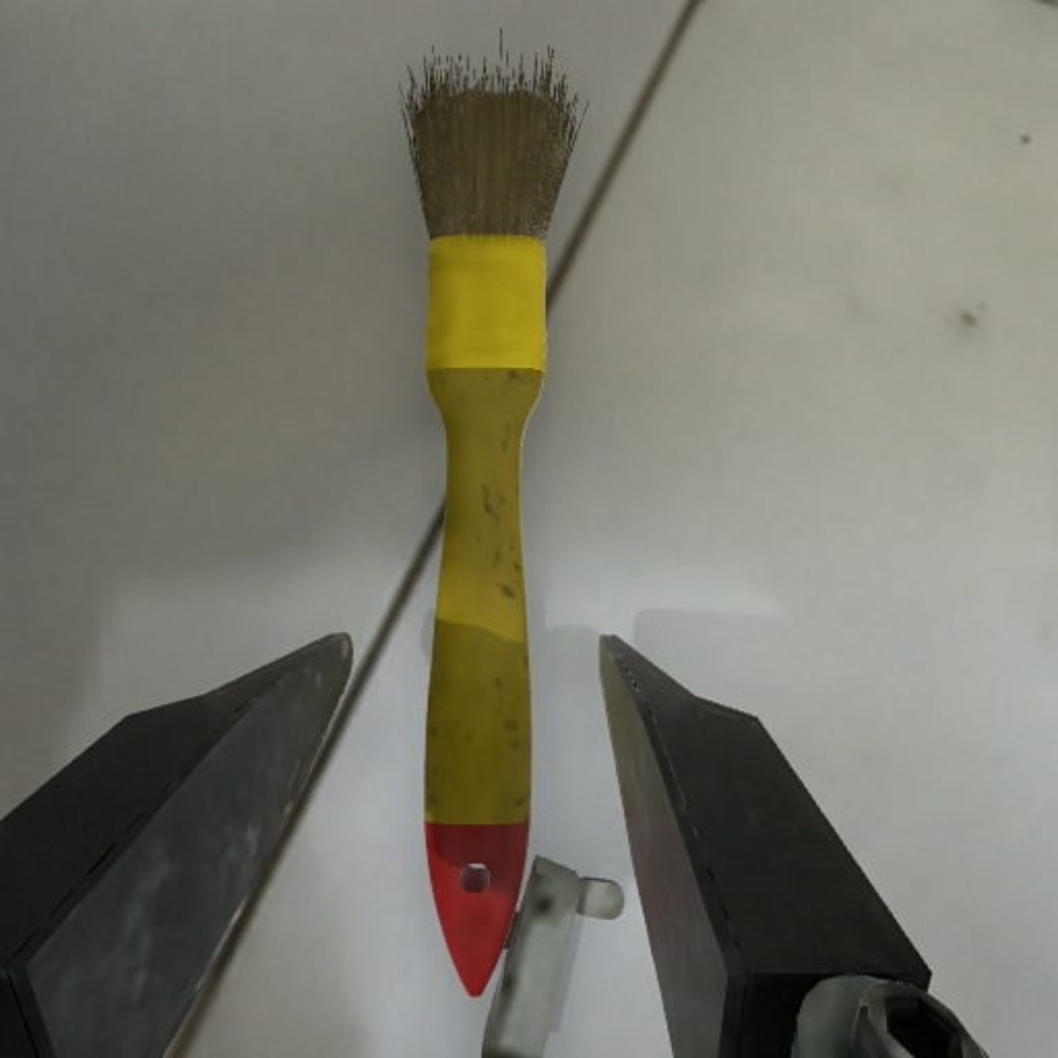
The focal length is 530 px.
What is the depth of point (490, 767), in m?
0.099
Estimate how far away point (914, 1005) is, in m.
0.027
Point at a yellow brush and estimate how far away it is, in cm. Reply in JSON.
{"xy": [501, 184], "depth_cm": 12.1}
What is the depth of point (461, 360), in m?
0.114
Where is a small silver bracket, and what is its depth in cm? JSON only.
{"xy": [532, 1003], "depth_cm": 9.4}
